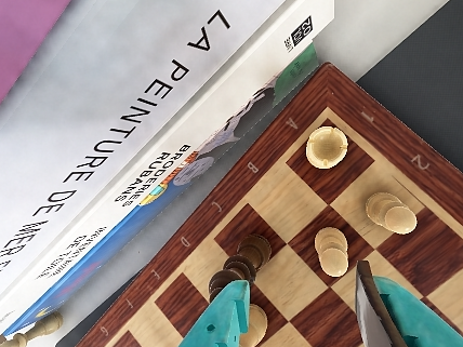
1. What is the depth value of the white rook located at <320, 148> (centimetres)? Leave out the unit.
8
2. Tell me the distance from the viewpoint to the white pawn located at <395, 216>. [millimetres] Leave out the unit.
80
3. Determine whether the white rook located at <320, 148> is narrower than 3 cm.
yes
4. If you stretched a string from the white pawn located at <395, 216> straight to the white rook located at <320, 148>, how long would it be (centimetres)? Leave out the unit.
4
